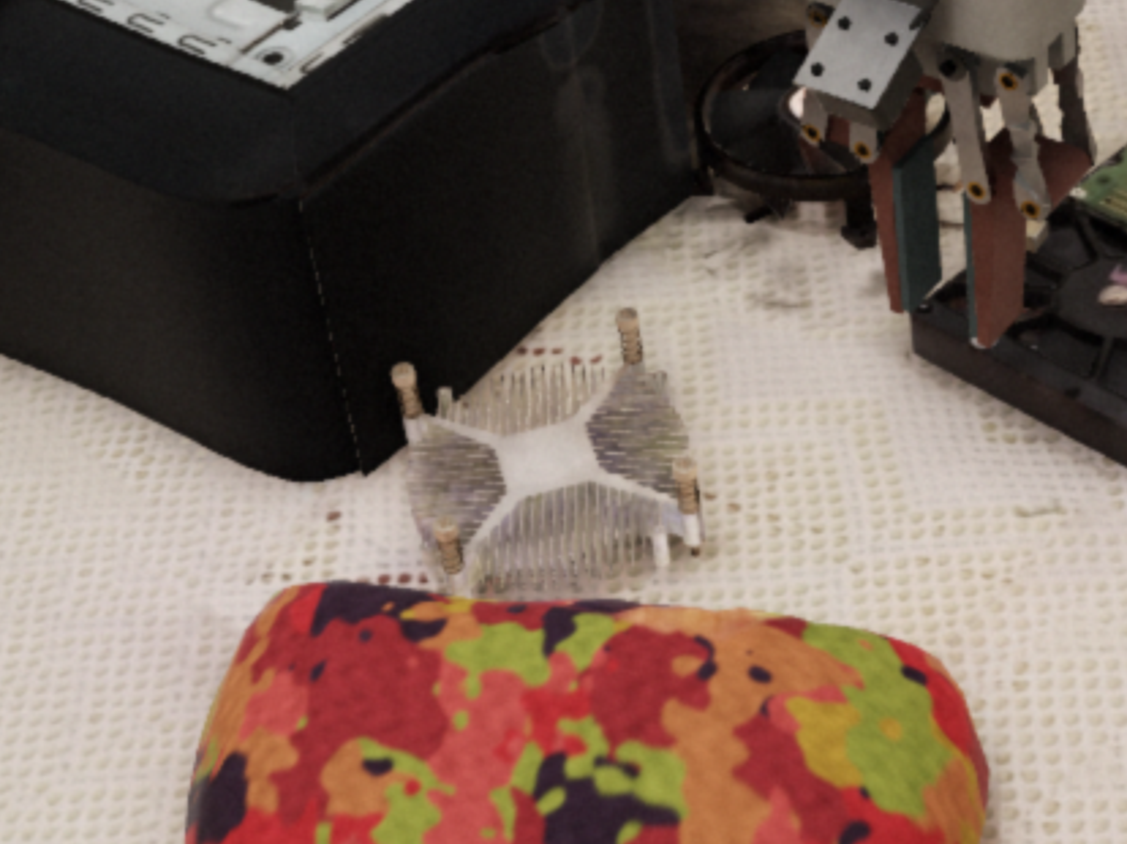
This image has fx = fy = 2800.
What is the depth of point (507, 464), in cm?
89.3
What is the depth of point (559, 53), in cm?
93.6
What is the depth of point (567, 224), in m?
0.974
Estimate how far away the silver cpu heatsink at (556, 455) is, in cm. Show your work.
True size ~ 9.1 cm
Opposite edges: (406, 490), (685, 427)
Size in pixels = sqrt((685 - 406)**2 + (490 - 427)**2) = 286 px
Depth = focal length * true size / size in pixels = 2800 * 9.1 / 286 = 89.1 cm
